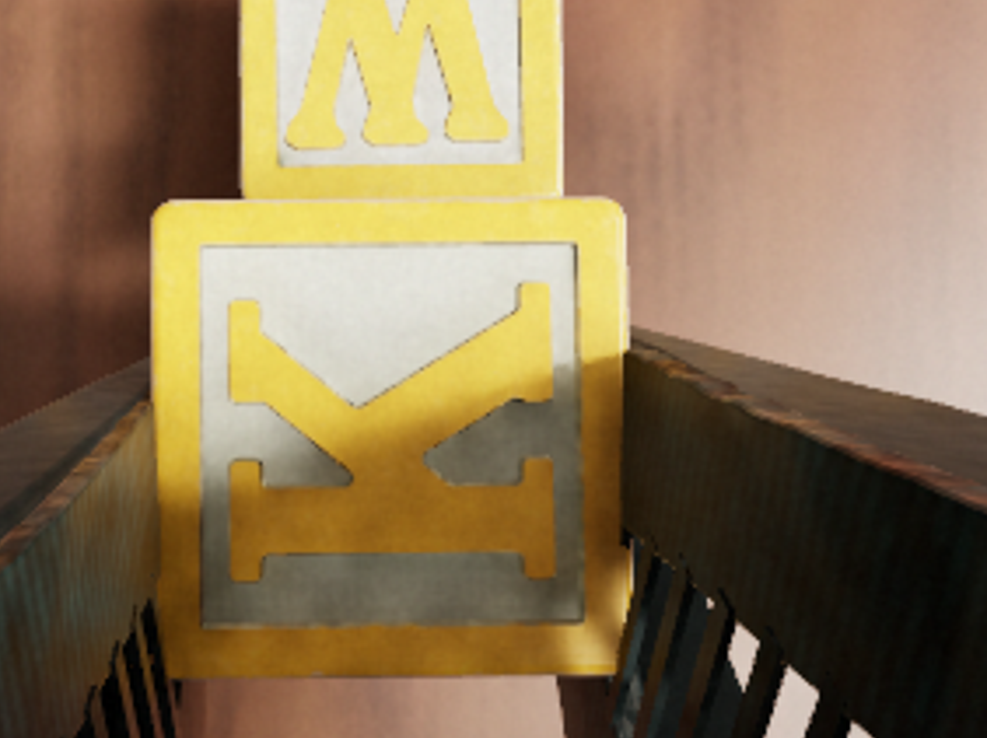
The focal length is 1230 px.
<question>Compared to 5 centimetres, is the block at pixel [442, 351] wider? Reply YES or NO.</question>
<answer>NO</answer>
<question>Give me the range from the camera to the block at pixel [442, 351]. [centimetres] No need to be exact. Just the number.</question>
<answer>8</answer>
